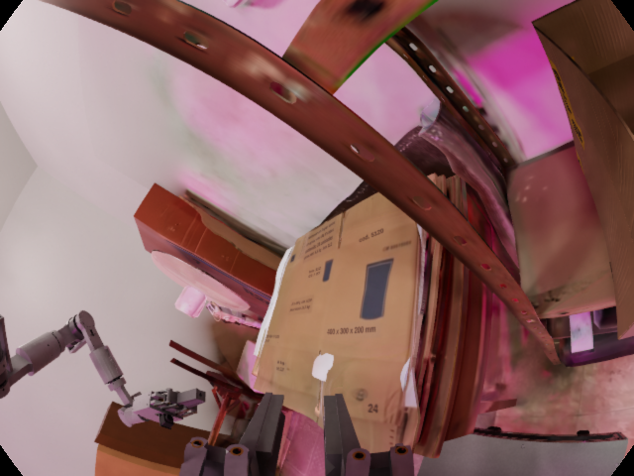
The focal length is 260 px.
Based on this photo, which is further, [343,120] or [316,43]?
[343,120]

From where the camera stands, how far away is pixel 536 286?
29.0 cm

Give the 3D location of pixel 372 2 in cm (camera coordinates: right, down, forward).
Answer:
(2.0, -8.5, 6.5)

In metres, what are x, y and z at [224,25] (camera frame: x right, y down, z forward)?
(-0.040, -0.091, 0.081)

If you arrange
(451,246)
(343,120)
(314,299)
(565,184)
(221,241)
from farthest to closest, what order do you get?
1. (221,241)
2. (314,299)
3. (565,184)
4. (451,246)
5. (343,120)

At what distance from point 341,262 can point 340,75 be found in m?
0.462

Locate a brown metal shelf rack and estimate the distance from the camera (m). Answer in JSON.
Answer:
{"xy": [330, 41], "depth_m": 0.084}

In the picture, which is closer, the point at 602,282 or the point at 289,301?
the point at 602,282

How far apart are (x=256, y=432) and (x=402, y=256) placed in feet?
1.203

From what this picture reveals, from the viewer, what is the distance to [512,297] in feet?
0.764

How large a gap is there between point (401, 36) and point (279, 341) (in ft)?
2.207

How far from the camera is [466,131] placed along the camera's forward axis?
36.6 centimetres

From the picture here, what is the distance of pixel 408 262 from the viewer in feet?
1.328

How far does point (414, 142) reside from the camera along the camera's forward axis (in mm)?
493

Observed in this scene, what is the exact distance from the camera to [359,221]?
1.760 ft

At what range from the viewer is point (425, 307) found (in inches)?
14.64

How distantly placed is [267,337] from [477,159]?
0.655 meters

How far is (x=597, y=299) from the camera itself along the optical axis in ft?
0.637
